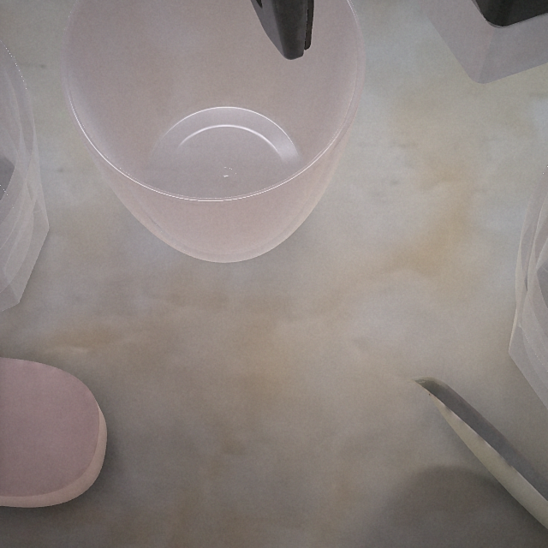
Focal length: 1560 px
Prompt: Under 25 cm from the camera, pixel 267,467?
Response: no

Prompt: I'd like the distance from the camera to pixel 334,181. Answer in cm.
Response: 48.8 cm

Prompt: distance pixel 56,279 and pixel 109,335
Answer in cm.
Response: 2.4 cm

